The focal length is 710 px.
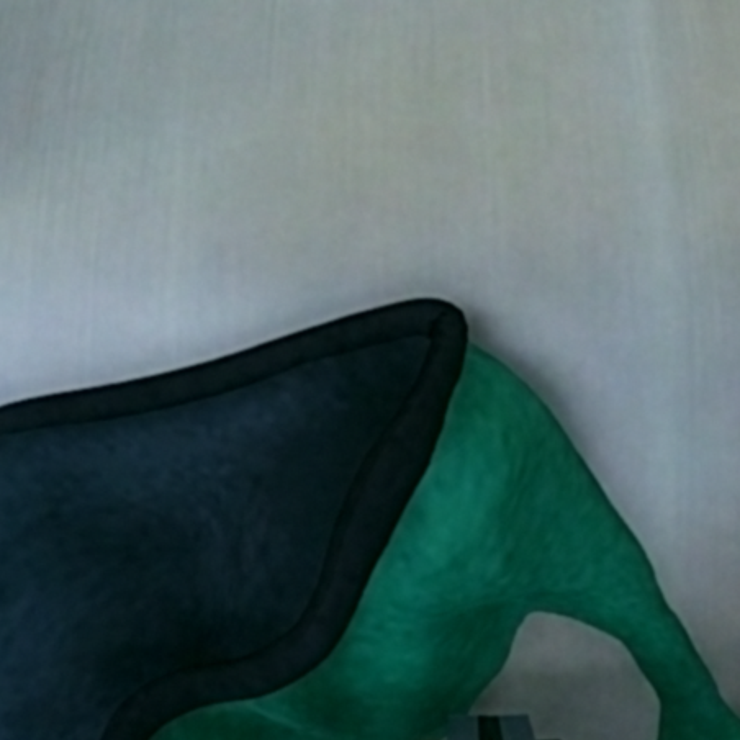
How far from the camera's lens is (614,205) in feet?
0.419

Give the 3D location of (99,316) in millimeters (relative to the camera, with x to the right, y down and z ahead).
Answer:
(-57, -10, 141)

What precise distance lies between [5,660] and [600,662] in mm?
115

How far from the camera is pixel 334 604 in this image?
0.351 ft

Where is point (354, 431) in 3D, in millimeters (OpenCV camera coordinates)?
(-3, 10, 119)

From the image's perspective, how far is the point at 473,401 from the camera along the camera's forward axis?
10.9 centimetres

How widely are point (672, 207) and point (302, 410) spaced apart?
80mm

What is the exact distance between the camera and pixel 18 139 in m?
0.144

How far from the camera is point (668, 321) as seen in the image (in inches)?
4.97

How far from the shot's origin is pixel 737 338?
124 mm

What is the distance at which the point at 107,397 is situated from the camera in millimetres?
131

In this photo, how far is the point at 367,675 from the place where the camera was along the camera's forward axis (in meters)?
0.116

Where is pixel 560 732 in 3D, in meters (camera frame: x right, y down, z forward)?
(0.036, 0.075, 0.128)

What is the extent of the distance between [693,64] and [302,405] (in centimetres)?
10.4

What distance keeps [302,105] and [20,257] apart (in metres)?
0.071

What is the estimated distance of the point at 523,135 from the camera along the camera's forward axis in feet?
0.427

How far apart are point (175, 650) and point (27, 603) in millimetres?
30

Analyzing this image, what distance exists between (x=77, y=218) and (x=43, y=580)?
0.244ft
